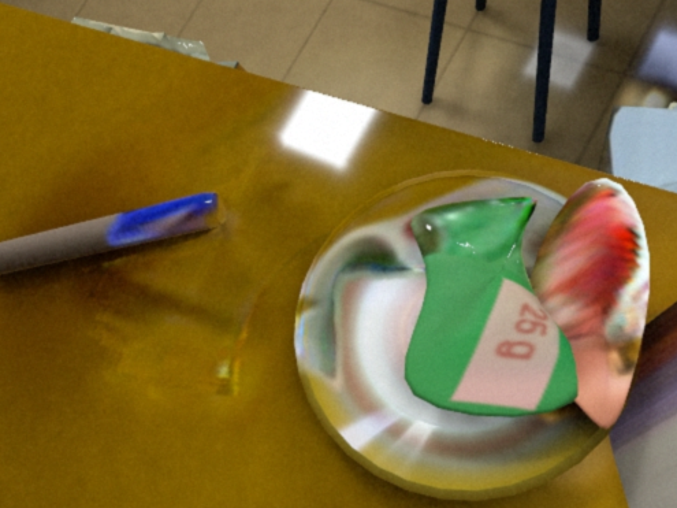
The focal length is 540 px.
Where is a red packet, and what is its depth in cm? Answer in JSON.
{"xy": [568, 270], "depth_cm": 22.4}
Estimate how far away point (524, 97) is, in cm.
119.0
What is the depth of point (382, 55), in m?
1.303
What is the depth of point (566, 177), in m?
0.275
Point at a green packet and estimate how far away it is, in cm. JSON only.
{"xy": [478, 311], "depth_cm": 22.6}
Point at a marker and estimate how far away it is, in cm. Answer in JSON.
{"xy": [84, 243], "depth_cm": 31.7}
